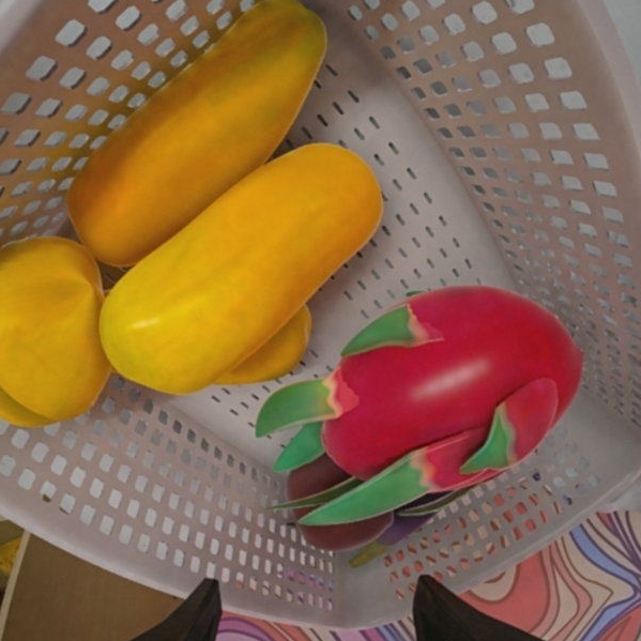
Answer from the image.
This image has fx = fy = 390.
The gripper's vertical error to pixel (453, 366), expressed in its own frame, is 78 mm up.
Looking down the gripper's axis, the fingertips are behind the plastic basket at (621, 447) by 72 mm.
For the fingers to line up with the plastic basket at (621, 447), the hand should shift 202 mm to the right.
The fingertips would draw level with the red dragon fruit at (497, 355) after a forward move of 24 mm.
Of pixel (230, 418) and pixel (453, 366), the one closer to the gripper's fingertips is pixel (453, 366).
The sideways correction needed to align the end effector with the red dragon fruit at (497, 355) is 63 mm to the right.
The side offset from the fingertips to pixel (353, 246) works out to 13 mm to the right.
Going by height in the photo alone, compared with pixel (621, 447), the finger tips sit lower.
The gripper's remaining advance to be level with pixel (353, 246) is 41 mm.
